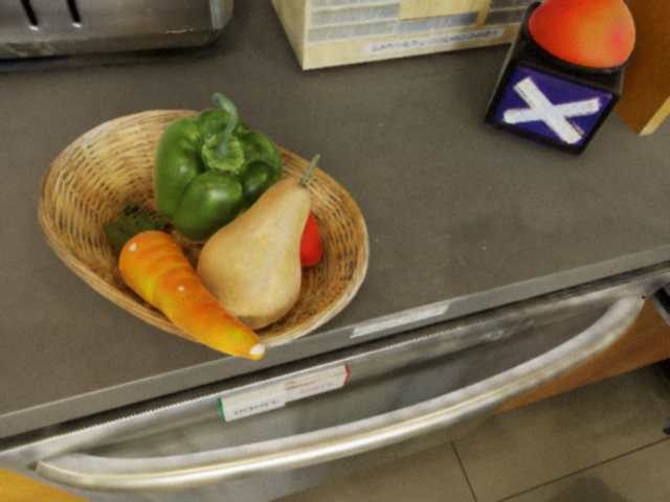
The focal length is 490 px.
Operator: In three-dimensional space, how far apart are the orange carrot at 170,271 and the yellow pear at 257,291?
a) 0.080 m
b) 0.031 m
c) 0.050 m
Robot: c
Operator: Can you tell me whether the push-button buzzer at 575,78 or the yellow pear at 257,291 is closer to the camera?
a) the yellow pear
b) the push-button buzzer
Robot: a
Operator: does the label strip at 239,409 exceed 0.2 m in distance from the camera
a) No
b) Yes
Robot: b
